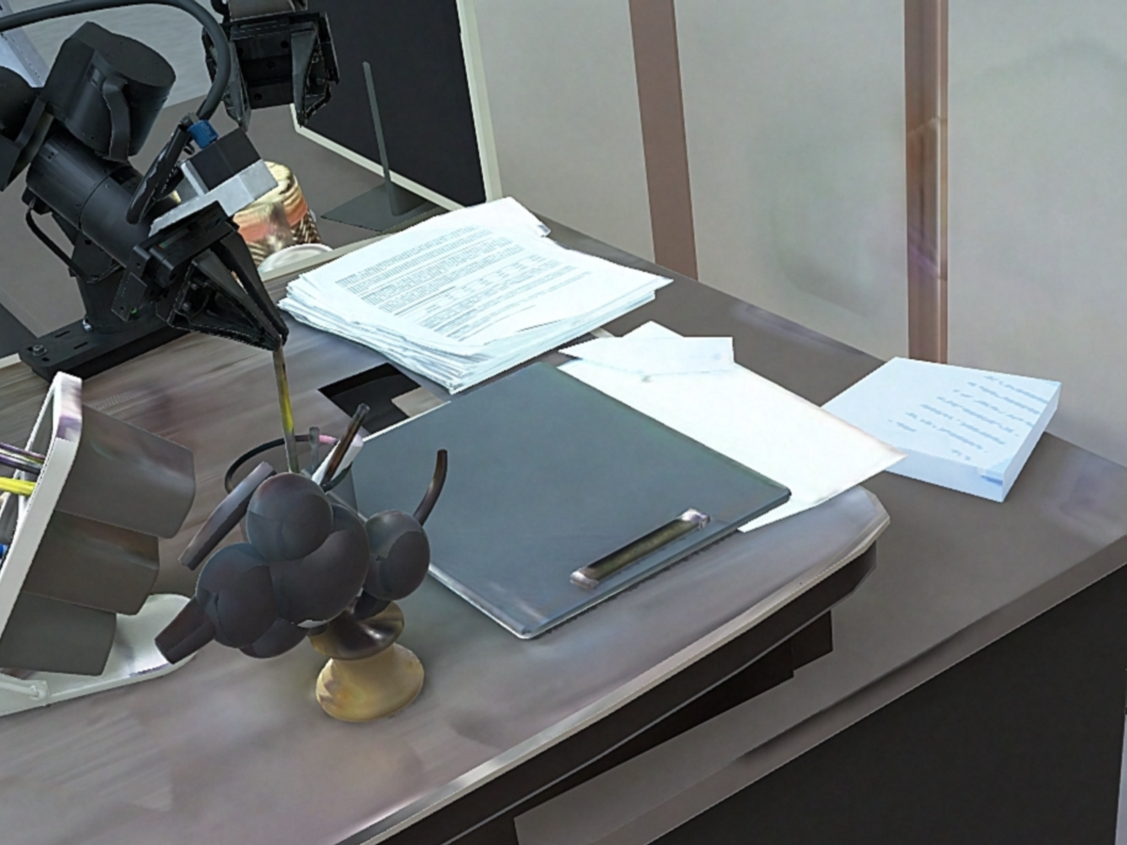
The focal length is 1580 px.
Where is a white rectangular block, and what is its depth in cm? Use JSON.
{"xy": [890, 405], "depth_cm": 140.2}
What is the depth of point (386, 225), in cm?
199.8
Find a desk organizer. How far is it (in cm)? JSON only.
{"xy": [112, 485], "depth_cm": 100.1}
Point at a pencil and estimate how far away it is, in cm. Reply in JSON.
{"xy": [288, 432], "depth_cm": 111.2}
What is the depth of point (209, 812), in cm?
95.0
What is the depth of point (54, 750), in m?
1.021
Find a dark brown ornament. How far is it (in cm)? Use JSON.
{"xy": [282, 591], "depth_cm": 93.8}
